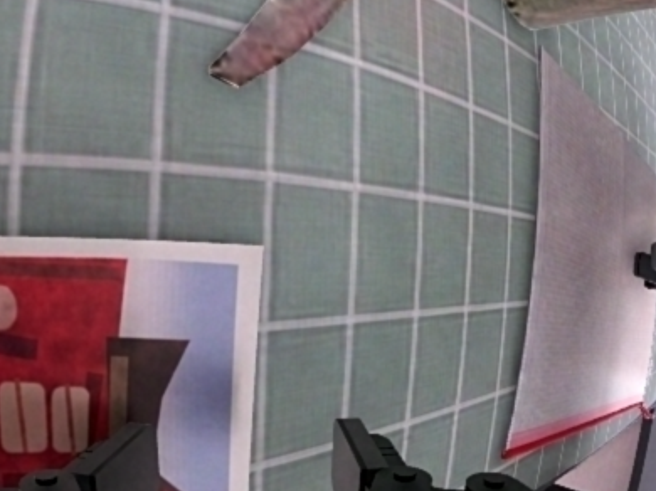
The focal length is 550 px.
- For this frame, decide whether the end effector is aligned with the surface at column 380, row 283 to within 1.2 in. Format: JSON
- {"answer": false}
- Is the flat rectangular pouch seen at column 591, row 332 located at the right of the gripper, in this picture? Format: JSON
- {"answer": true}
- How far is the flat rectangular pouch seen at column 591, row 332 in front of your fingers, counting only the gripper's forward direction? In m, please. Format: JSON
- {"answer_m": 0.194}
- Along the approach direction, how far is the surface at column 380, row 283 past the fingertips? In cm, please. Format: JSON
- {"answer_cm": 6.3}
